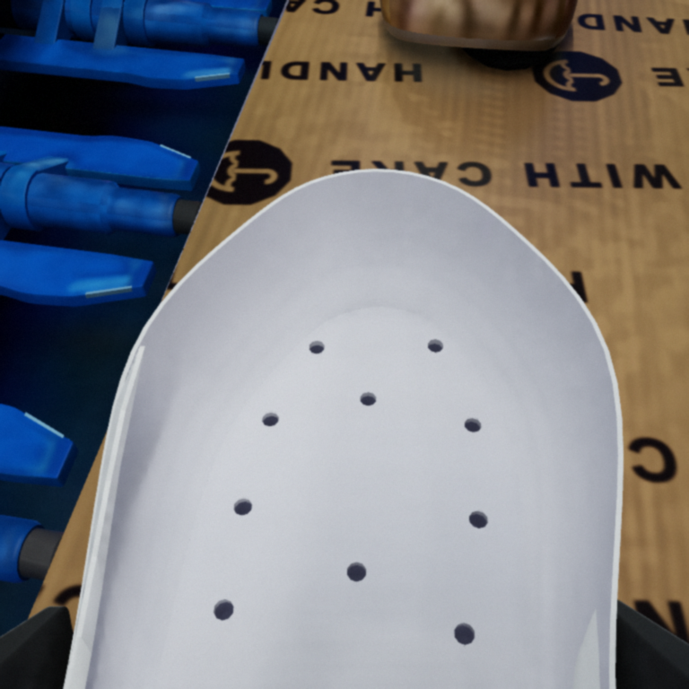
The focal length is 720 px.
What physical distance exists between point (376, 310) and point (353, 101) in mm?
143

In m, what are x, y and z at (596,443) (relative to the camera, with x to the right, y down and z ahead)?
(0.041, 0.016, 0.118)

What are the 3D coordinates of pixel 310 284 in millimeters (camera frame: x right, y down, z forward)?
(-7, -12, 151)

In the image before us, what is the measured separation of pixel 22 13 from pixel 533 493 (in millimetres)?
385

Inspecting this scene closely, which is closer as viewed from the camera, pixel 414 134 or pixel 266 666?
pixel 266 666

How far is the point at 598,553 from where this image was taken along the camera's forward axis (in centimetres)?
10.7

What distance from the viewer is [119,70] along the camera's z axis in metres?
0.360

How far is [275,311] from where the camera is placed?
14.8cm

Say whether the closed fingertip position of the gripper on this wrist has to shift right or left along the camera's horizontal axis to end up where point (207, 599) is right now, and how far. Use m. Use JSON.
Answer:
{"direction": "left", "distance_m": 0.020}

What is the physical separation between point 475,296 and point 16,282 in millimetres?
199

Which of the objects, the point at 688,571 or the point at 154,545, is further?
the point at 688,571

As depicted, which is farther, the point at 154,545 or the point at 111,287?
the point at 111,287

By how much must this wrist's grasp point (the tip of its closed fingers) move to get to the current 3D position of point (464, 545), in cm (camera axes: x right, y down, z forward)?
(2.2, -1.1, 1.0)

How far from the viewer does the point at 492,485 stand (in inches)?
5.03

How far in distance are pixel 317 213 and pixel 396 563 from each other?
6.9 cm

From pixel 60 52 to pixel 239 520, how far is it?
32.9 cm

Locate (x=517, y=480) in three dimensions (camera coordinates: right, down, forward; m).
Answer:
(0.031, 0.024, 0.128)

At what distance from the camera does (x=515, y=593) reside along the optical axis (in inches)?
4.55

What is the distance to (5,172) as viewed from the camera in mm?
292

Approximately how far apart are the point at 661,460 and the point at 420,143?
5.32 inches

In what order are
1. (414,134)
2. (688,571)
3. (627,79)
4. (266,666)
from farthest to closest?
1. (627,79)
2. (414,134)
3. (688,571)
4. (266,666)

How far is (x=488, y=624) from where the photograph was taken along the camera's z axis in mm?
113

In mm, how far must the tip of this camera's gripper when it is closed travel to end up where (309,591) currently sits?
8

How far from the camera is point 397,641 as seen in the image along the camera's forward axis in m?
0.112

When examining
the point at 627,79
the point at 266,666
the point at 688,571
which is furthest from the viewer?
the point at 627,79

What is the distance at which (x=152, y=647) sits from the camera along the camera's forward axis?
11.1cm
